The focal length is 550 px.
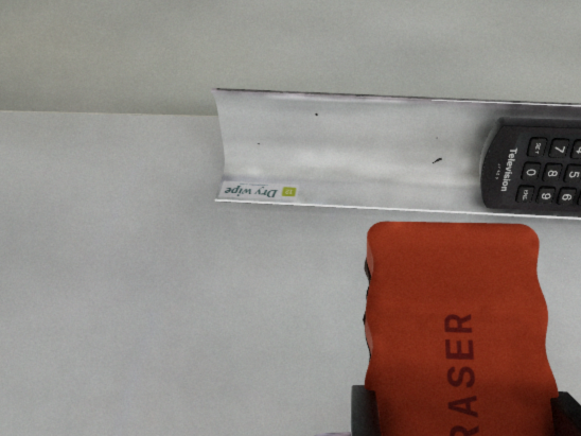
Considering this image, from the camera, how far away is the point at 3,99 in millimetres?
481

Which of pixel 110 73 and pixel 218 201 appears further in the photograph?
pixel 110 73

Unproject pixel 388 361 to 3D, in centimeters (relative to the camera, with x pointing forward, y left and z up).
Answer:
(15.6, -2.9, -4.2)

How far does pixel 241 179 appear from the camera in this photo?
0.342 m

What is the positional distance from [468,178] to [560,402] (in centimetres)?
20.3

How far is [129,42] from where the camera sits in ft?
1.805

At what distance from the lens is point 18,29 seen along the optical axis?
1.898 feet

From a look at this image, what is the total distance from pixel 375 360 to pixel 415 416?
0.063 ft

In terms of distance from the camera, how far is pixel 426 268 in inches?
6.67

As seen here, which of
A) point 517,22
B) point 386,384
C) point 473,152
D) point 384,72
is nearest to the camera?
point 386,384

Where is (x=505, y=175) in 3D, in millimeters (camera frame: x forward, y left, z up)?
(298, -118, 23)

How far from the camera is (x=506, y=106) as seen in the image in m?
0.297

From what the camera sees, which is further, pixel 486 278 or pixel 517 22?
pixel 517 22

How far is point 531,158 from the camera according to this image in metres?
0.291

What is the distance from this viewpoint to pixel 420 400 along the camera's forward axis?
5.89 inches

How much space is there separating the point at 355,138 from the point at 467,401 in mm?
205

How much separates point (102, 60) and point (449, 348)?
1.513 ft

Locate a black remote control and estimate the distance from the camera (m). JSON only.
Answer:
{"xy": [559, 146], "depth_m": 0.283}

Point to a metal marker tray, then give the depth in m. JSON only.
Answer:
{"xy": [418, 162], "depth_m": 0.332}
